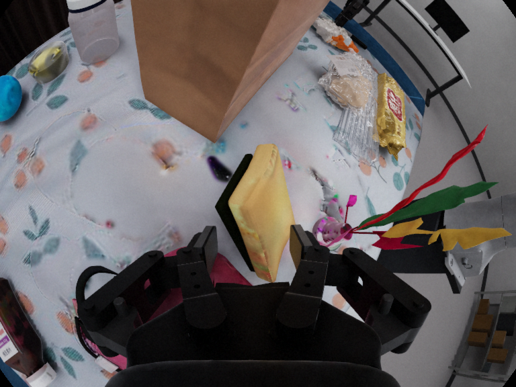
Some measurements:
How far past the fingertips, in the pointing direction, is the wafers?
[A] 156 millimeters [B] 111 millimeters
A
Along the approach direction, how far must the gripper still advance to reach the colourful ornament at (x=330, y=236)?
[A] 16 millimeters [B] 56 millimeters [C] 37 millimeters [D] 24 millimeters
B
what move, relative to the hand itself, reaches the small round container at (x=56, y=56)
[A] 251 millimeters to the left / 202 millimeters up / 44 millimeters forward [B] 251 millimeters to the left / 202 millimeters down / 44 millimeters forward [C] 251 millimeters to the right / 202 millimeters up / 44 millimeters forward [D] 251 millimeters to the right / 202 millimeters down / 44 millimeters forward
A
how far in front of the tool tip is the white jar at (x=93, y=48), along the approach
[A] 62 millimeters [B] 130 millimeters
A
